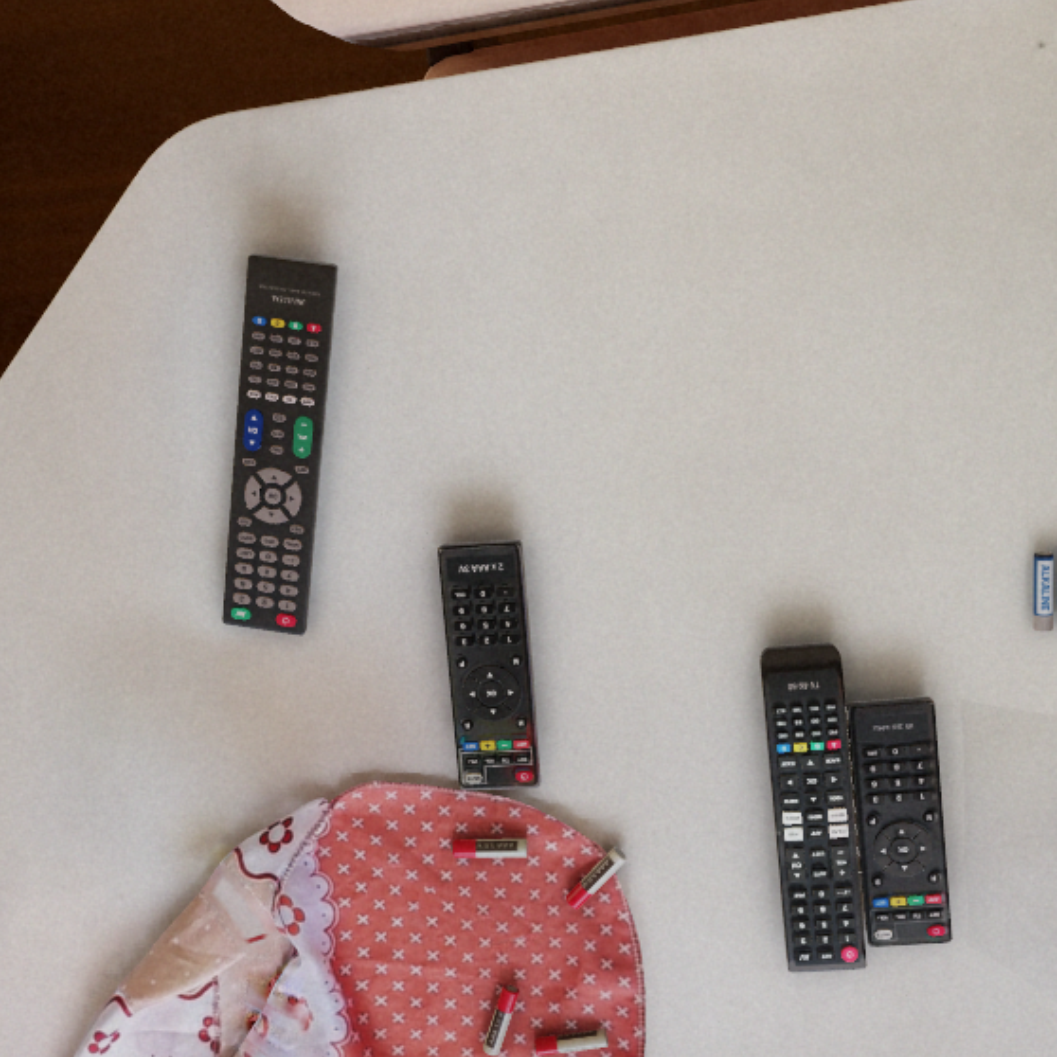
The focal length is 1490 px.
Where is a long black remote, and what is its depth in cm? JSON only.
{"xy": [292, 349], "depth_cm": 81.1}
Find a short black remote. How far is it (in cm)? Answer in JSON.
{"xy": [904, 756], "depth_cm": 82.1}
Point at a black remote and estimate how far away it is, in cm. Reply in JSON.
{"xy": [813, 680], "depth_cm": 81.6}
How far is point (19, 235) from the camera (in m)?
1.632
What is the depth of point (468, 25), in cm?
83.6
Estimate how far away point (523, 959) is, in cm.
89.0
